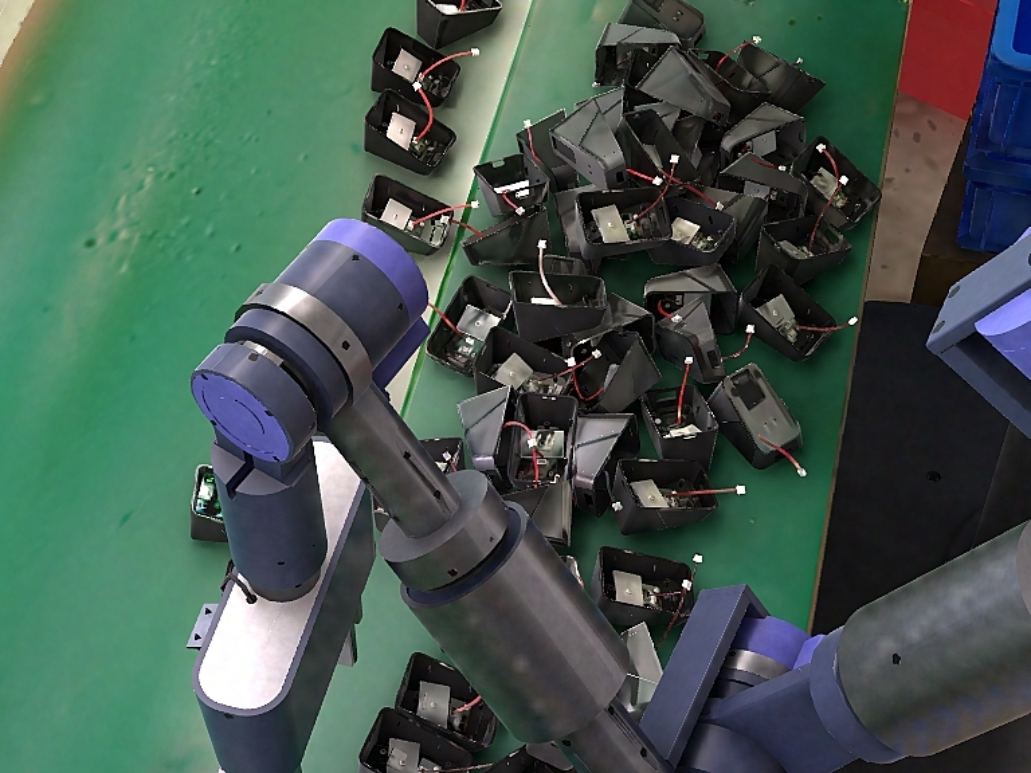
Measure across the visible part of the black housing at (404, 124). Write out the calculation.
Physical size ≈ 6.6 cm
Edge pixels: (373, 104), (446, 153)
Size in pixels = √((446 − 373)² + (153 − 104)²) = 88 px
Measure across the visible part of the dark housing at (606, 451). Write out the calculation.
Physical size ≈ 6.3 cm
Edge pixels: (606, 415), (606, 509)
Size in pixels = 509 − 415 = 94 px
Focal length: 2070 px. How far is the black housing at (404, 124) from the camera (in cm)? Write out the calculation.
Distance from the camera = focal length × physical size / size in pixels = 2070 × 6.6 / 88 = 155.2 cm
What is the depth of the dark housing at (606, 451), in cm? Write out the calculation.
Distance from the camera = focal length × physical size / size in pixels = 2070 × 6.3 / 94 = 138.7 cm
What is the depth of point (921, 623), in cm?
93.9
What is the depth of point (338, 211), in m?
1.544
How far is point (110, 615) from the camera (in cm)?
133.8
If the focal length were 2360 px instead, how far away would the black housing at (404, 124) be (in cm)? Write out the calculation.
Distance from the camera = focal length × physical size / size in pixels = 2360 × 6.6 / 88 = 177.0 cm
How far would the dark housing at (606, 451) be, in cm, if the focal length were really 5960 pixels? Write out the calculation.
Distance from the camera = focal length × physical size / size in pixels = 5960 × 6.3 / 94 = 399.4 cm
